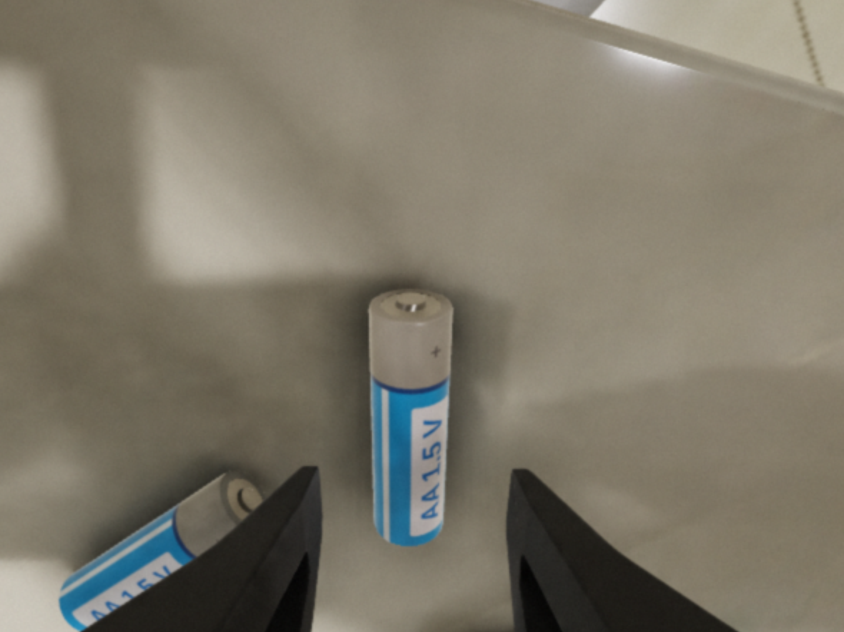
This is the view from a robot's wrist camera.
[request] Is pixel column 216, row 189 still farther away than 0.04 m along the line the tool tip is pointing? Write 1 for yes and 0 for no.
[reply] 0
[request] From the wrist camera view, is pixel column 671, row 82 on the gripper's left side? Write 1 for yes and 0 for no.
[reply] 0
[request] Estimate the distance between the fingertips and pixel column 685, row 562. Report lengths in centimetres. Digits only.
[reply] 7.4
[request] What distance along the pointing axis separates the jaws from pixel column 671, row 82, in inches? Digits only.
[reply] 0.7
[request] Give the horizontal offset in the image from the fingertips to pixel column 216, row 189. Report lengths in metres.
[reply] left by 0.033
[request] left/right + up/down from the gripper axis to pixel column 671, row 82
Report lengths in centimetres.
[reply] right by 3.9; up by 6.6
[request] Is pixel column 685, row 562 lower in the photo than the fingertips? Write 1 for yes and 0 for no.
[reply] 1
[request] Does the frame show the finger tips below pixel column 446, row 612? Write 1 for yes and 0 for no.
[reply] 0
